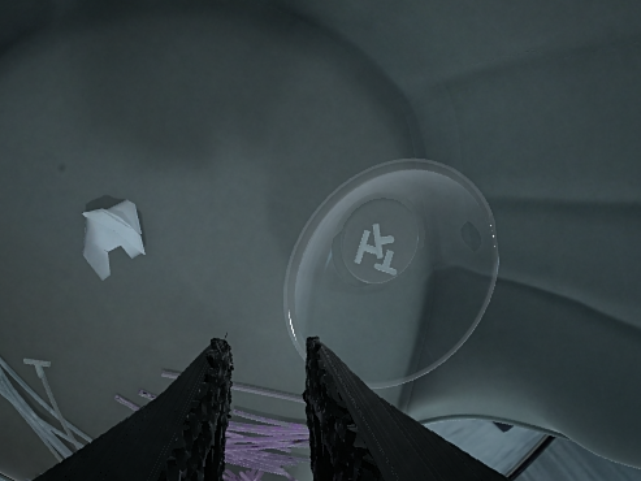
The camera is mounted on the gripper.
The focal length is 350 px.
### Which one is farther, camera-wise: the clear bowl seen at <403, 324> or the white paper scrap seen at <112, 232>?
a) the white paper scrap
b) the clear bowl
b

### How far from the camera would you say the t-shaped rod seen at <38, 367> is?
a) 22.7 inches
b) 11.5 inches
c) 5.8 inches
c

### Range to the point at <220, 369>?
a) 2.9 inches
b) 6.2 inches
a

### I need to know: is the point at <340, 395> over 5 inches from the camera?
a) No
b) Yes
a

